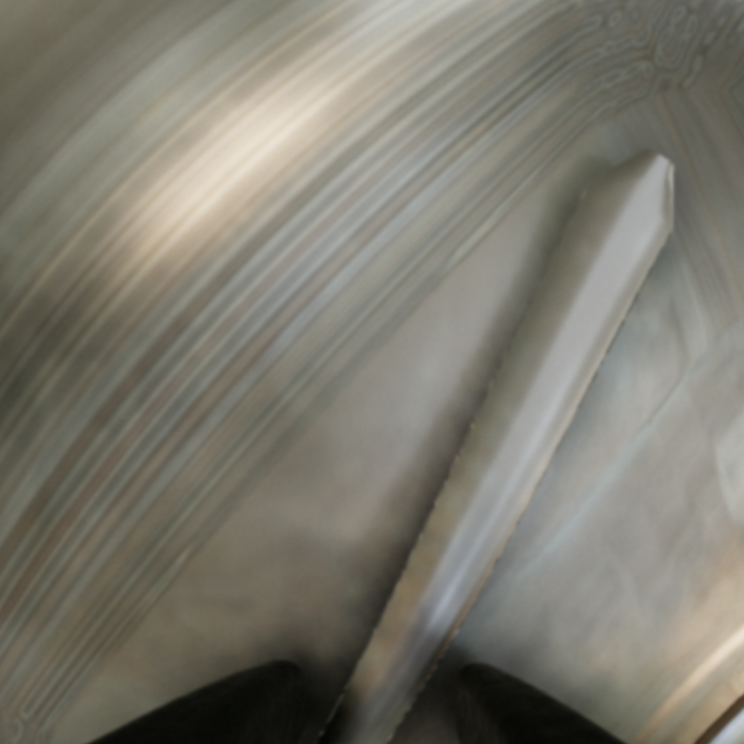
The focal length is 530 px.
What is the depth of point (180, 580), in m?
0.075
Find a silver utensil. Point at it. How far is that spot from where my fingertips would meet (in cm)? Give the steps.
Where the fingertips would meet: at (378, 695), depth ≈ 6.5 cm
Silver utensil: at (477, 487), depth ≈ 6.9 cm
Forward = object depth - fingertip depth = 6.9 - 6.5 = 0.4 cm
Right of the fingertips ≈ 1.3 cm
Down from the fingertips ≈ -2.9 cm
Distance = sqrt(forward^2 + right^2 + down^2) = sqrt(0.4^2 + 1.3^2 + (-2.9)^2) = 3.2 cm
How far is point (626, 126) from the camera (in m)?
0.086
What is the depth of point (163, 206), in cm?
7.1
